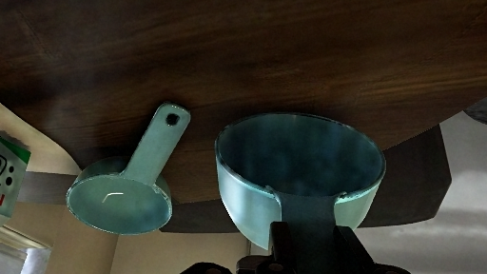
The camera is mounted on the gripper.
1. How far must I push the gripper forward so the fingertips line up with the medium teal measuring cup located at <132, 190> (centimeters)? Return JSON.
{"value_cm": 18.9}
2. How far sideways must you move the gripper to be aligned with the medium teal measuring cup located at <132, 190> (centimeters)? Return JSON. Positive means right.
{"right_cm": -12.7}
